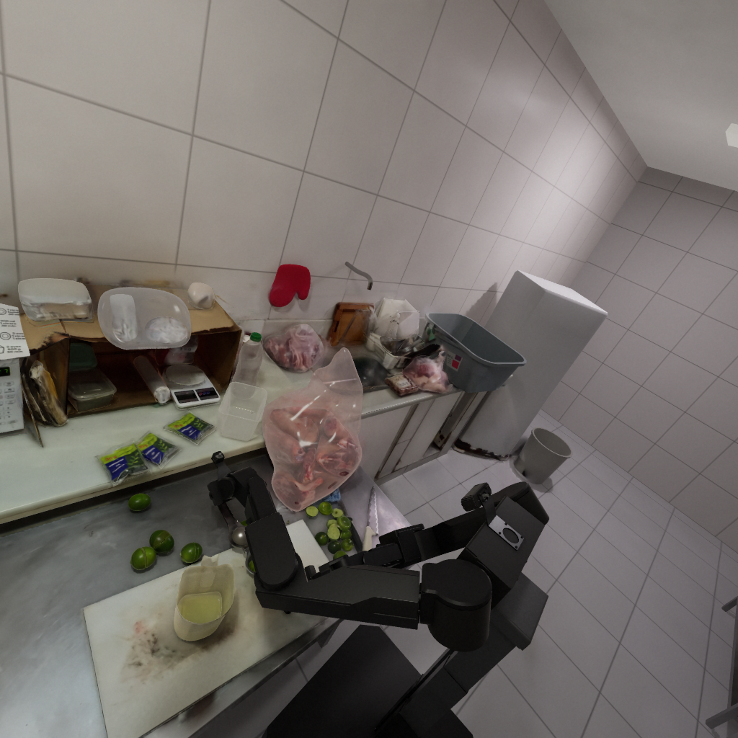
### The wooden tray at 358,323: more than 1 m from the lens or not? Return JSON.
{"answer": true}

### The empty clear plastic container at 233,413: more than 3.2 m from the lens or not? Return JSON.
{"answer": false}

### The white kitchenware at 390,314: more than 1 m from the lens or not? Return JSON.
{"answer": true}

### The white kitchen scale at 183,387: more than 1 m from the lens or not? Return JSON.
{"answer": true}

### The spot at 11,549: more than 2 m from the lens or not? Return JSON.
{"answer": false}

